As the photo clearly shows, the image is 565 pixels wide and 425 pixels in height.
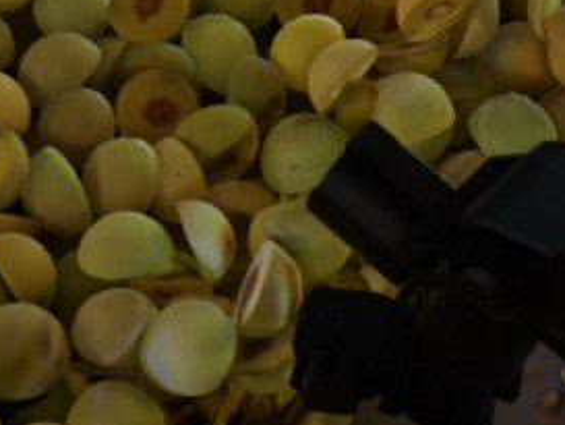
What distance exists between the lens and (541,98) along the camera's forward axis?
0.953m

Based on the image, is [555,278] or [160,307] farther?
[160,307]

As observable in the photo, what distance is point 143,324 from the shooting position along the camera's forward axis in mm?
791

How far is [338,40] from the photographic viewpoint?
36.34 inches

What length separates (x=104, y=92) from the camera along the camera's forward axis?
923 mm

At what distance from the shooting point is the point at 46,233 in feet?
2.912

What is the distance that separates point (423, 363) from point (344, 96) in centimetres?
31.9

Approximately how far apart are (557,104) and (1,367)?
17.67 inches

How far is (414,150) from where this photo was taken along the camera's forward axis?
894 millimetres

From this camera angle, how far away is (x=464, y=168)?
89.7 centimetres

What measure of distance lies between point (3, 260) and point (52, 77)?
14.9 centimetres

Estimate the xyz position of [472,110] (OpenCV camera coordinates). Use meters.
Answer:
(0.142, -0.076, 0.935)

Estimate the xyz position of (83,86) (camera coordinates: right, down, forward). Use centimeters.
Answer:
(-14.6, -9.3, 90.7)

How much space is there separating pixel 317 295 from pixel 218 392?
0.152 metres

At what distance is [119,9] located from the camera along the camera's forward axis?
3.002ft

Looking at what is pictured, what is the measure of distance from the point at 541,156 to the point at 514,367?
4.77 inches

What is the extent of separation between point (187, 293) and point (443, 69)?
0.270 meters

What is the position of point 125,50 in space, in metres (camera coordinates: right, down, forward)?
(-0.116, -0.120, 0.913)

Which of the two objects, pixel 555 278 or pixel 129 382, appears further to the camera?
pixel 129 382

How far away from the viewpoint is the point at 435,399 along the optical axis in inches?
25.31
